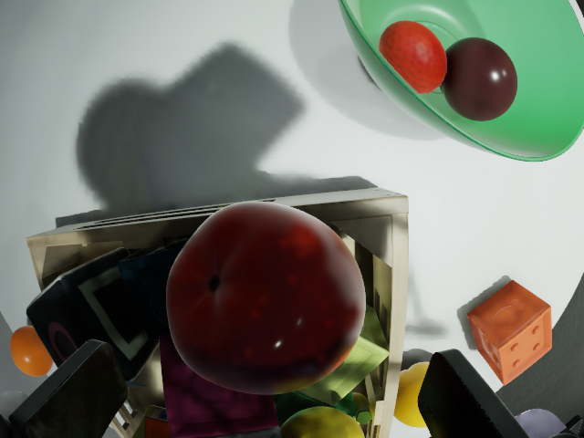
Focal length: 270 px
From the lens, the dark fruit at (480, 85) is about 4 in away.
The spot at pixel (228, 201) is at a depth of 7 in.
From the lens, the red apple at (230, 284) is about 3 in away.
